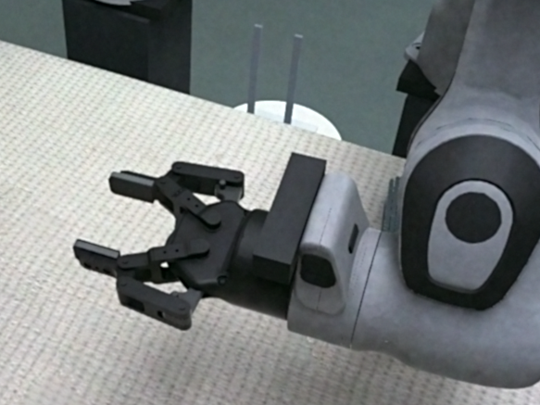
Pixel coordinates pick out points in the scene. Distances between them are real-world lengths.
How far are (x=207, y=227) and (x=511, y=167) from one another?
0.720 feet

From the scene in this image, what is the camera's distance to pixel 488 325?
57.0cm

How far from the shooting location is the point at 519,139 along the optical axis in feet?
1.83

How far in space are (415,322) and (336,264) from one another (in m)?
0.07

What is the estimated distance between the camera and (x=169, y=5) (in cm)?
116.5

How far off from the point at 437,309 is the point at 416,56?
0.58 metres

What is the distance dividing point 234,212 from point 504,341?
0.687 ft

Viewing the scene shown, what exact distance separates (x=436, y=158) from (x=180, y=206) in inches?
8.00

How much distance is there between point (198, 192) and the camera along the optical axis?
2.250 ft

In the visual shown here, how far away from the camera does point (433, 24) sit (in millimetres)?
1050

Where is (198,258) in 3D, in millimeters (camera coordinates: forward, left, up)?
(622, 53, -41)

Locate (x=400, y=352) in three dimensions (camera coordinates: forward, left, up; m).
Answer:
(0.596, -0.088, -0.102)

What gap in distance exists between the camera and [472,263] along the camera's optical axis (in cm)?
54.6

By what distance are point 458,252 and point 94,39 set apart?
0.80 metres

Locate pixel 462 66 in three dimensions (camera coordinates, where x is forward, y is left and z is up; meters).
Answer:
(0.645, -0.139, 0.099)

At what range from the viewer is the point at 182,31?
1.28m

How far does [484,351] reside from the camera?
0.57m

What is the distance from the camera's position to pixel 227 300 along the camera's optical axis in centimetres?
62.3
